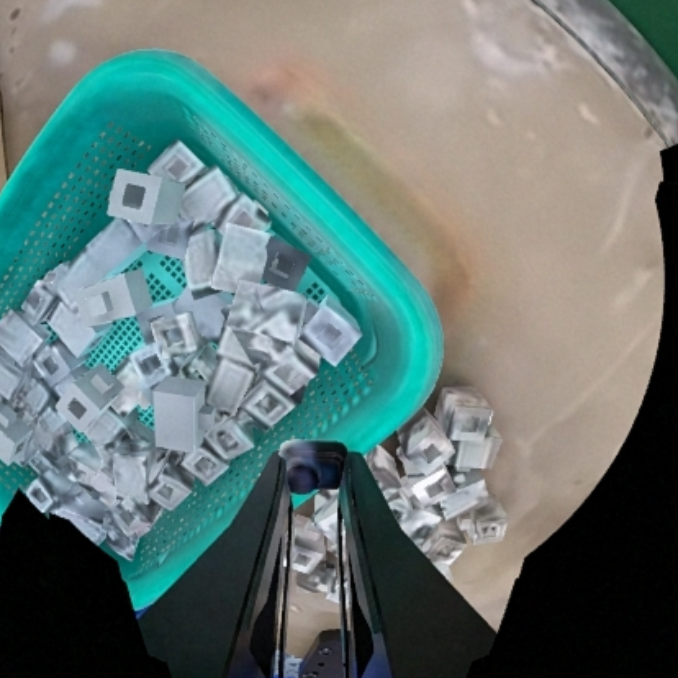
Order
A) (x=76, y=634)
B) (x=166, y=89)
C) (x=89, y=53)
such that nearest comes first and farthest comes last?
(x=76, y=634) < (x=166, y=89) < (x=89, y=53)

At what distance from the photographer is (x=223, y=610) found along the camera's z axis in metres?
0.05

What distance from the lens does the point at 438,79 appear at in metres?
0.15

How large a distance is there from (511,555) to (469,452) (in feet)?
0.35

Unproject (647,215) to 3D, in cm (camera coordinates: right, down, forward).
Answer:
(16.0, -6.3, 17.1)

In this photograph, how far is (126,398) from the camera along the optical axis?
0.17m

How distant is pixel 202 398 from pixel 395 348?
0.08 meters

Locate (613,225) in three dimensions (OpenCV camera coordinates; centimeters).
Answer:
(13.5, -5.5, 17.2)

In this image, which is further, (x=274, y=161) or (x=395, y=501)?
(x=395, y=501)

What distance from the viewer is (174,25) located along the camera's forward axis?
14.1cm

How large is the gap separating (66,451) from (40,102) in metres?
0.17

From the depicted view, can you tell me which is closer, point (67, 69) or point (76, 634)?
point (76, 634)

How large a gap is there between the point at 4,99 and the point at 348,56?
175 mm

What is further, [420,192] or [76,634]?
[420,192]

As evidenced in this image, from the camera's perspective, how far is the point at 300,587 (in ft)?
0.67

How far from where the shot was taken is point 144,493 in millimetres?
164

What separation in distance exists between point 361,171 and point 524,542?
0.754ft

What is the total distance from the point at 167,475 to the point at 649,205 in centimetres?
26.6

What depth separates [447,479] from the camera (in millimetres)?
177

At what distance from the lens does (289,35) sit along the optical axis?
14.6cm

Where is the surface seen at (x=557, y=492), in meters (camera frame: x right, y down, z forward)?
(0.129, 0.089, 0.213)

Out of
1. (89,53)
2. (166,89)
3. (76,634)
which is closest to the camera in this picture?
(76,634)

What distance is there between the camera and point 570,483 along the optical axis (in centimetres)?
21.2
